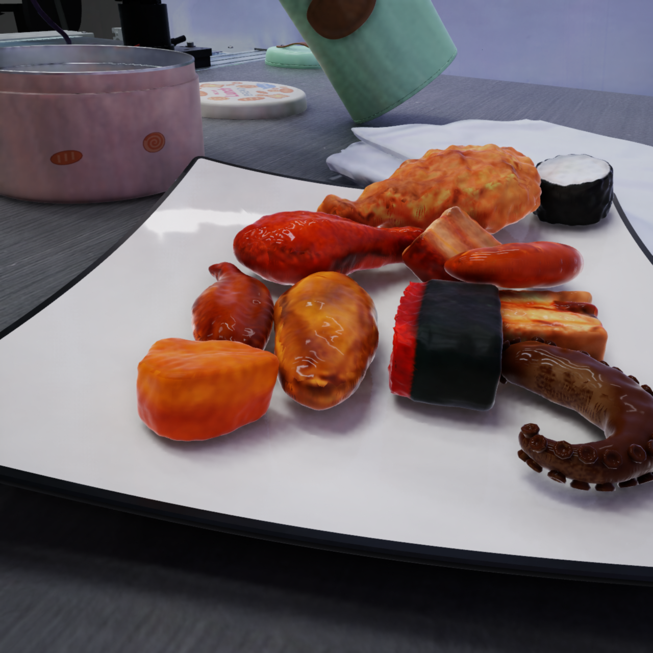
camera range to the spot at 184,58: 36 cm.
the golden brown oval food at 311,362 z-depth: 14 cm.
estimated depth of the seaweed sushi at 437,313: 15 cm.
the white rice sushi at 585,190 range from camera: 24 cm.
